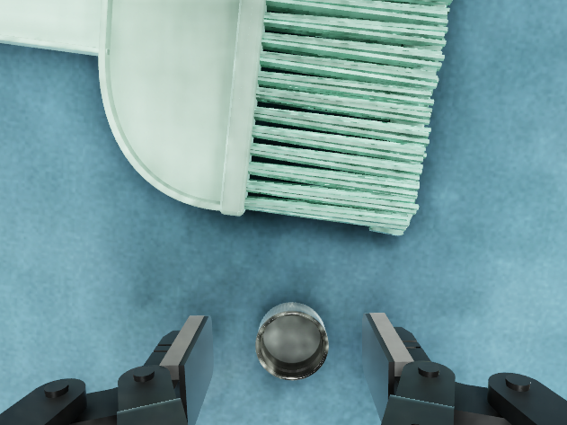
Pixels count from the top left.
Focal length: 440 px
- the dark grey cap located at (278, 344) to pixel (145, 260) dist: 2.3 inches
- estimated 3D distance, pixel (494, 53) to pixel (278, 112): 3.1 inches
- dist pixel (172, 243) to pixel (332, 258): 2.4 inches
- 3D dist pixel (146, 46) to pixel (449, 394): 5.3 inches
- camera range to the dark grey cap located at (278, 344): 6.5 inches
